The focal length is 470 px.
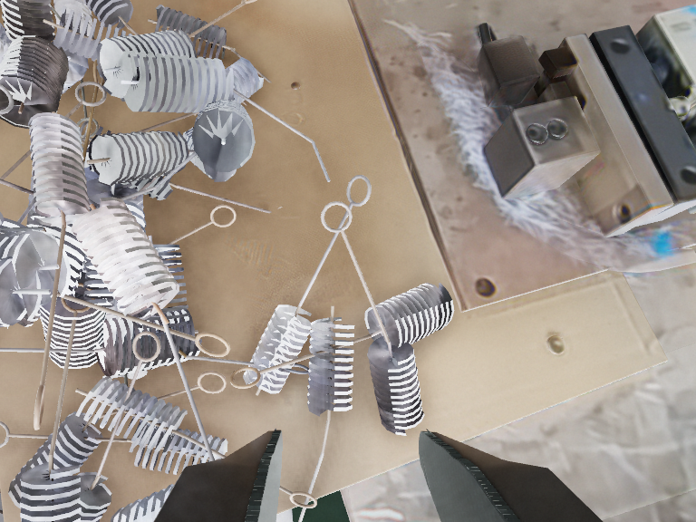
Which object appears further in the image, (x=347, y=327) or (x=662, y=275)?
(x=662, y=275)

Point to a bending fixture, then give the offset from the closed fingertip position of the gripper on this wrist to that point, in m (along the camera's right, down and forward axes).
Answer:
[608,75], offset (0.127, -0.133, 0.132)

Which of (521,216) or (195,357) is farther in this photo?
(521,216)

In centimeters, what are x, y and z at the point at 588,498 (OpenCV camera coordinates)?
(11.1, 11.1, 23.0)

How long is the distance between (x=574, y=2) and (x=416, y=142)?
5.43 inches

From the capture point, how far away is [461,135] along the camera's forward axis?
0.266m

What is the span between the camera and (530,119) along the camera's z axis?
0.744 ft

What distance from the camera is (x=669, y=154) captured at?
22.8 cm

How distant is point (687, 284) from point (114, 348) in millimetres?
286

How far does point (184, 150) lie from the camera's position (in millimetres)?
204

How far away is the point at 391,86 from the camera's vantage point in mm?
271

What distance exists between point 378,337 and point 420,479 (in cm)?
7.0

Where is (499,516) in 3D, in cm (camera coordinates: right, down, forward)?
(2.0, 3.3, 6.4)

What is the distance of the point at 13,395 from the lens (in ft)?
0.712

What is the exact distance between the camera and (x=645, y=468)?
23.6 cm

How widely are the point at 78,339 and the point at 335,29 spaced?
8.84 inches

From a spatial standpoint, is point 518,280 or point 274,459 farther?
point 518,280

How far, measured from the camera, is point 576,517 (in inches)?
2.51
